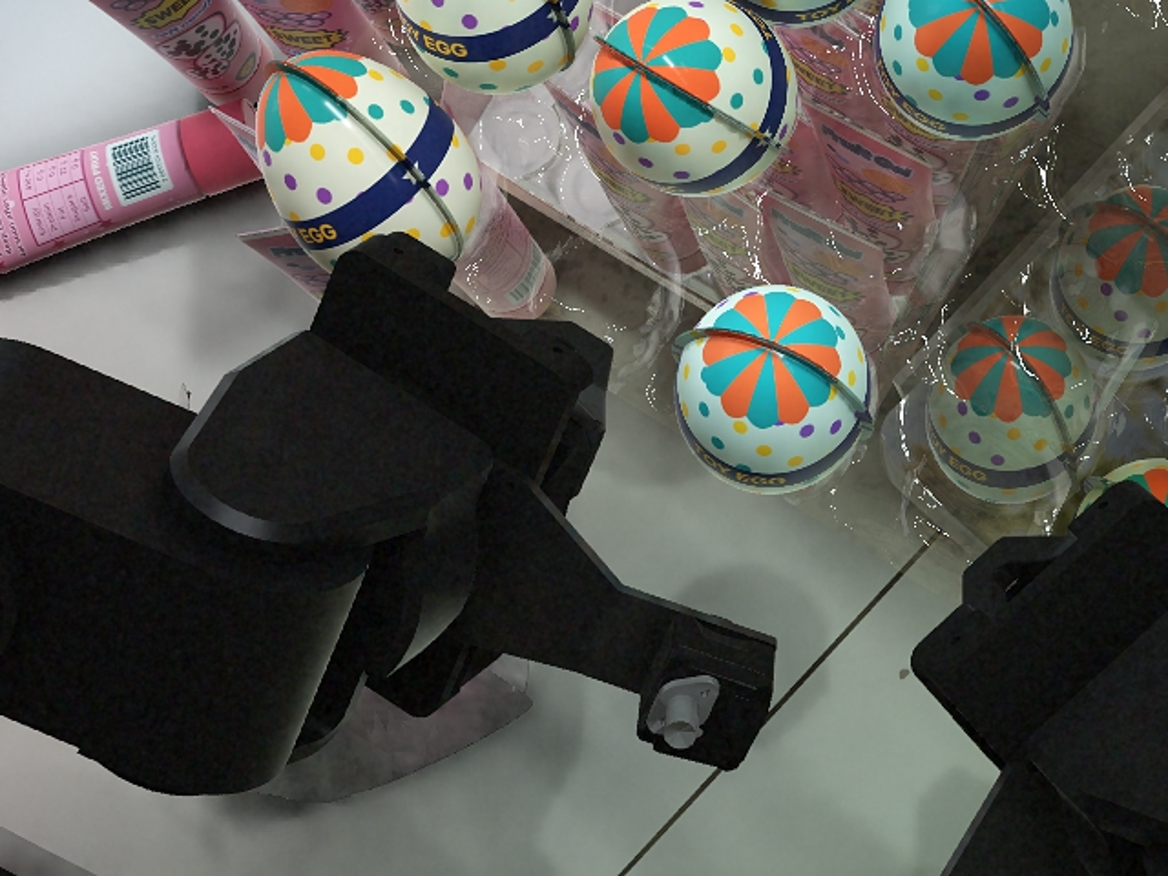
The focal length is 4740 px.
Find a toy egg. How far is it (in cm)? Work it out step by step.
Position in the image: (396, 163)
Edge pixels: (261, 168), (470, 146)
Apparent size = √((470 − 261)² + (168 − 146)²) = 210 px
Real size ≈ 5.3 cm
Distance from the camera = focal length × real size ÷ apparent size = 4740 × 5.3 ÷ 210 = 119.6 cm
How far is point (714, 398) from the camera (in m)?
1.13
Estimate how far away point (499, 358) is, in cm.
108.5
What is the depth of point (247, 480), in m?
1.02
